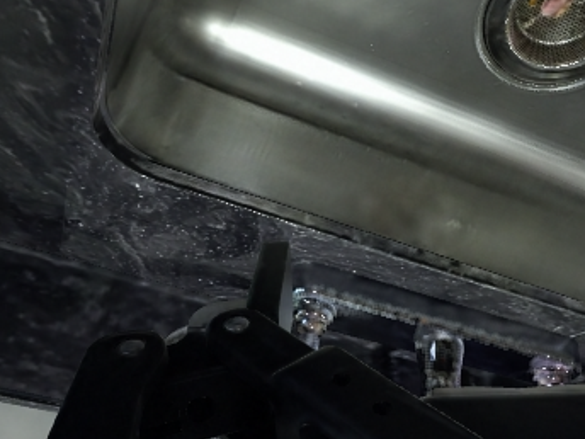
Looking at pixel (x=145, y=339) and the sink strainer at (x=536, y=39), what sits nearer the lens is pixel (x=145, y=339).
Straight-line distance, pixel (x=449, y=99) to the sink strainer at (x=536, y=39): 0.076 m.
The straight-line distance between pixel (x=145, y=339) and pixel (x=94, y=150) is 0.259 m.
Taking depth into account, pixel (x=490, y=58) and pixel (x=262, y=101) are 0.172 m apart.
The vector from pixel (x=308, y=77) to pixel (x=283, y=96) has a length of 0.025 m.
Pixel (x=449, y=99) appears at a camera distance of 0.465 m.
Comparing pixel (x=490, y=58) with pixel (x=94, y=150), the object at greater depth is pixel (x=490, y=58).
The camera sees pixel (x=308, y=77) at a depth of 0.450 m.
